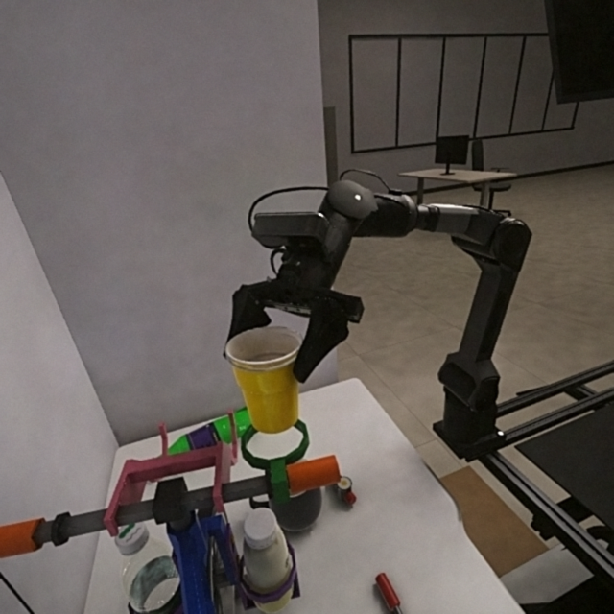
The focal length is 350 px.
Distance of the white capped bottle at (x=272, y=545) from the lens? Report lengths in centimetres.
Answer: 40.5 cm
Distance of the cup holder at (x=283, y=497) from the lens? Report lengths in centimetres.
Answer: 31.9 cm
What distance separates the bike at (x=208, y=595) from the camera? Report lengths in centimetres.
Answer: 34.4 cm
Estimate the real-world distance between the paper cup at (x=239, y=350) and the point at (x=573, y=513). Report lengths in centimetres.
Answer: 67.6 cm
